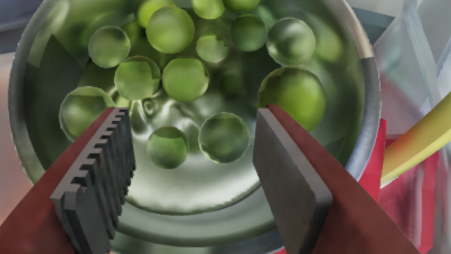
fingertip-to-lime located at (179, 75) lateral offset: 0.6 centimeters to the left
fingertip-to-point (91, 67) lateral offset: 6.0 centimeters to the left
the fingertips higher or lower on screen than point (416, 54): lower
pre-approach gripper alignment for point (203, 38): 0.6 centimeters to the right; 2.3 centimeters up
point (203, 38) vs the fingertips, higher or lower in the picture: higher
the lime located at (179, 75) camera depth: 12.0 centimeters
